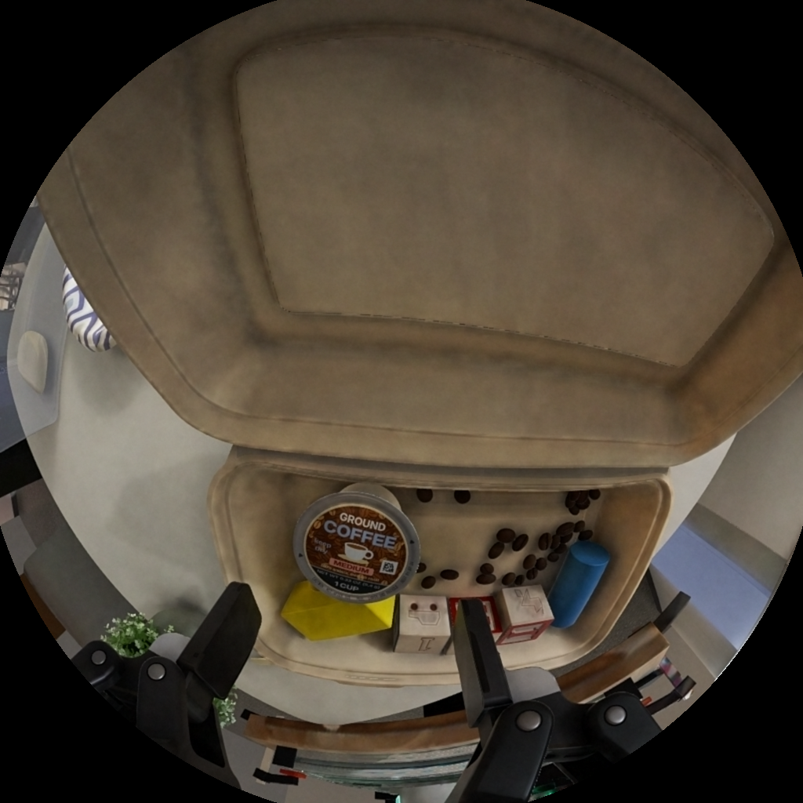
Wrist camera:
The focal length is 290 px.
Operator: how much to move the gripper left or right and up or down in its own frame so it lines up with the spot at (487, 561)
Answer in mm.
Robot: Right 67mm, down 39mm
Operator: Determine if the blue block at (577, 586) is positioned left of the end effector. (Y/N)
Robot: N
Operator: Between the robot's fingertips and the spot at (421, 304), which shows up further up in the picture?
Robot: The spot at (421, 304)
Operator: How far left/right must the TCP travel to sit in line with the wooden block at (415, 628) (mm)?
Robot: Right 24mm
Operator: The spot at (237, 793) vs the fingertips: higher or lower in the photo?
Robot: Lower
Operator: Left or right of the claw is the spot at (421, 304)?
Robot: Right
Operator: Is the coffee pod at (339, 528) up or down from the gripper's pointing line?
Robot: Up
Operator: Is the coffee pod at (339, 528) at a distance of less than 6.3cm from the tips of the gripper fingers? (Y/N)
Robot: Y
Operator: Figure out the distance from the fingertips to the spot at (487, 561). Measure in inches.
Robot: 4in
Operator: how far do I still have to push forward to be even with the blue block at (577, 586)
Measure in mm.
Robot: 42mm
